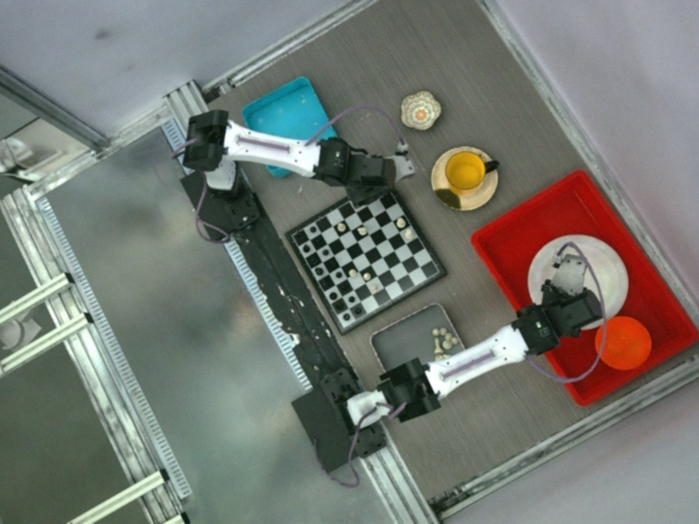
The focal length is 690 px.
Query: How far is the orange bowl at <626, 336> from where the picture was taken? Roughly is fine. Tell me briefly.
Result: 1.5 m or so.
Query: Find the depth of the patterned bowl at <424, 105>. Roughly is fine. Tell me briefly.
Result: Looks like 1.7 m.
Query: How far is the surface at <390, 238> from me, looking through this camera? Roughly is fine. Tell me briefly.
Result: It's roughly 1.6 m from the lens.
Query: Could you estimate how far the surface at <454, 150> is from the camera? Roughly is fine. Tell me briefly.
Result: Approximately 1.6 m.
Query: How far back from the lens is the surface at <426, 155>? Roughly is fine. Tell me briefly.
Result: 1.7 m.
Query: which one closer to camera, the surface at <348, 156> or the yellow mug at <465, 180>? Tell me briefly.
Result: The surface at <348, 156> is nearer.
